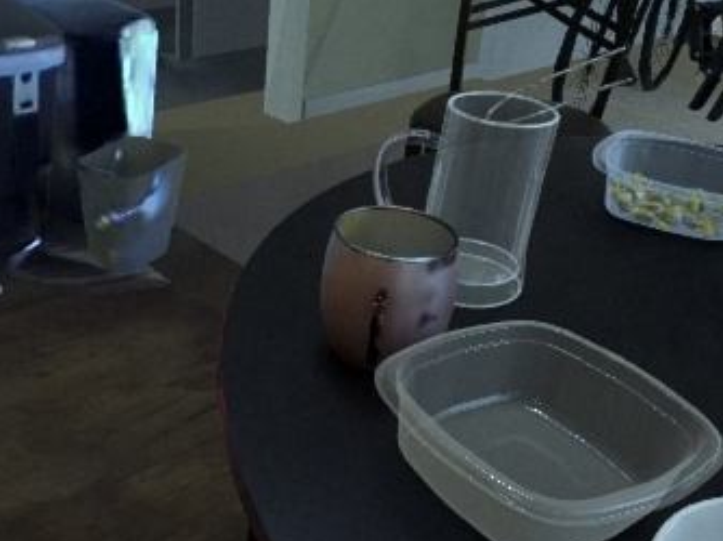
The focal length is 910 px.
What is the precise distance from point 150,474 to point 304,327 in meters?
1.016

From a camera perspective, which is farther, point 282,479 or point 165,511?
point 165,511

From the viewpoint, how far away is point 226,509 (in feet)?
5.118

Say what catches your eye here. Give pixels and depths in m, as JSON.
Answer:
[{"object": "copper mug", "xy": [369, 262], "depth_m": 0.611}, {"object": "clear lunchbox", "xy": [719, 206], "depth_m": 0.910}, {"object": "empty clear plastic container", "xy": [529, 412], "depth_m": 0.646}, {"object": "clear glass mug", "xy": [507, 178], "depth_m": 0.717}]

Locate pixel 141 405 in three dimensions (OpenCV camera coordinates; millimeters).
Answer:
(-440, 271, 1780)

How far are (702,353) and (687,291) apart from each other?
106 millimetres

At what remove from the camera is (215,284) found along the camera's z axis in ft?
7.365

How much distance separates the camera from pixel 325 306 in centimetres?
65.0

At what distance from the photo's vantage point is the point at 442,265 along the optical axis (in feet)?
2.039

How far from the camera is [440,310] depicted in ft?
2.083

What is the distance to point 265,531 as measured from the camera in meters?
0.512

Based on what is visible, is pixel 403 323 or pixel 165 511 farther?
pixel 165 511

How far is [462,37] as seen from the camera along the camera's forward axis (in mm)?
2355

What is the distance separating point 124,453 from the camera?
1649 mm

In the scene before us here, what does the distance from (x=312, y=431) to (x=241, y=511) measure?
1.030m

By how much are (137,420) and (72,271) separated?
63.3 cm

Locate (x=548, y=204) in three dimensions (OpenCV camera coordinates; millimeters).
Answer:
(192, -70, 981)
